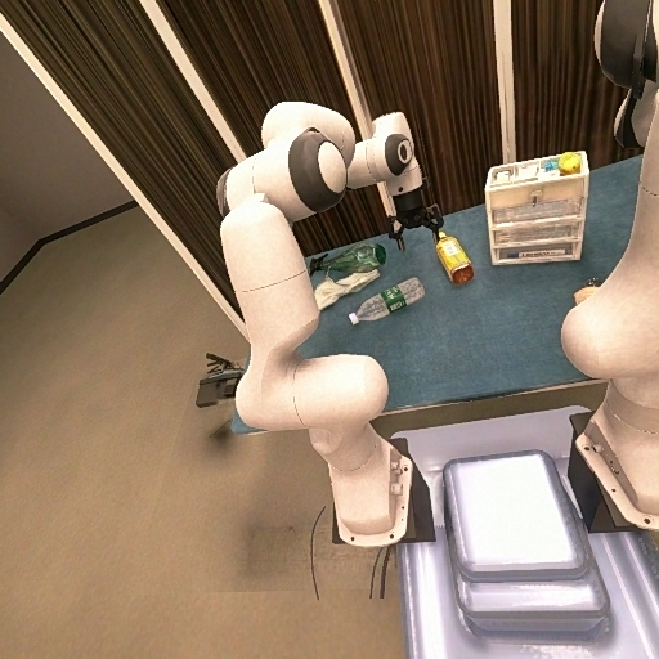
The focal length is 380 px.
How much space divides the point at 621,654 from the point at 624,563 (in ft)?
0.572

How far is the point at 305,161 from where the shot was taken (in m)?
0.499

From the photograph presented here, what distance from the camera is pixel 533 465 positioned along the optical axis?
0.717 m

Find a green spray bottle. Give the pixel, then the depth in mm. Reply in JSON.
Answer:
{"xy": [344, 263], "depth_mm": 1276}

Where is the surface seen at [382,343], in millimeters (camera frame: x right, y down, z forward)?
(150, 38, 1080)

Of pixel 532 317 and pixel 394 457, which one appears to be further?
pixel 532 317

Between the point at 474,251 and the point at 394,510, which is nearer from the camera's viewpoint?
the point at 394,510

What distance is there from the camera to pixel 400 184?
3.087 feet

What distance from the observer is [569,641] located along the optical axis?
0.819m

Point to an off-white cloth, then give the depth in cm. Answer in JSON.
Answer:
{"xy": [355, 282], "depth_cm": 124.6}

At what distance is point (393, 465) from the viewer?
76.8 cm

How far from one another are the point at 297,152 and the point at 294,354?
29.4 cm

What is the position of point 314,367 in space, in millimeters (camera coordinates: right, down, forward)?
(-22, 57, 581)

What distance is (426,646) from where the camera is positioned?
902 millimetres

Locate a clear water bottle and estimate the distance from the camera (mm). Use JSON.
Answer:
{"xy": [390, 299], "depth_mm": 1098}

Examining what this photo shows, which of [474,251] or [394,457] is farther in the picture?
[474,251]

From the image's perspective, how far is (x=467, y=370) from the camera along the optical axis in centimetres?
92.7

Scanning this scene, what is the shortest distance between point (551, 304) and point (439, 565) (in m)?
0.728

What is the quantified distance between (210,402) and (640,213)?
2108 mm

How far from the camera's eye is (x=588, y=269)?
97.7cm
